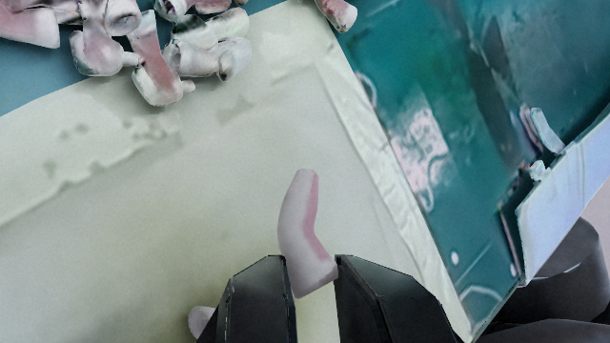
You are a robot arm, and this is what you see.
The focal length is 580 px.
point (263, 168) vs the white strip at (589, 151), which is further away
white strip at (589, 151)

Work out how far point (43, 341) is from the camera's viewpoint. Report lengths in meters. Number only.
0.119

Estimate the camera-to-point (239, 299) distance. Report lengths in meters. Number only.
0.070

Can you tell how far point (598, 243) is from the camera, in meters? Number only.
0.370

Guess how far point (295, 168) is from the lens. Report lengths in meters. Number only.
0.174

